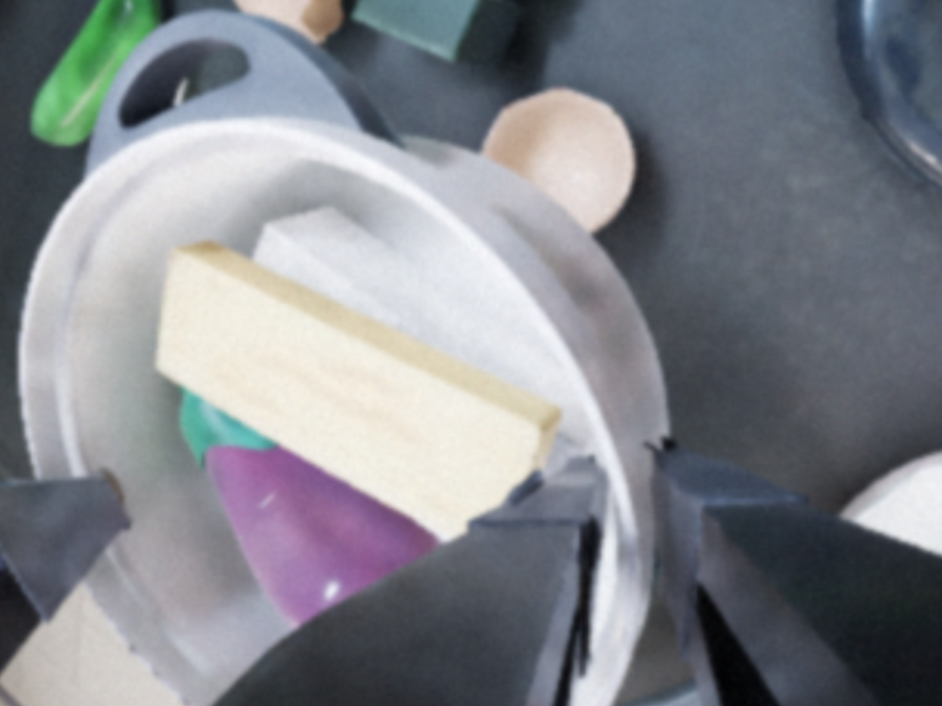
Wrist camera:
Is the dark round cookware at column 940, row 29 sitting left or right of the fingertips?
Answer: right
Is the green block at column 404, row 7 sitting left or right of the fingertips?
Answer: left
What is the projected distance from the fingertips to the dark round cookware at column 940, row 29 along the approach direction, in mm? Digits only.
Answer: 118
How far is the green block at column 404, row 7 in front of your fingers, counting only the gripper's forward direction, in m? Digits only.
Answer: 0.131
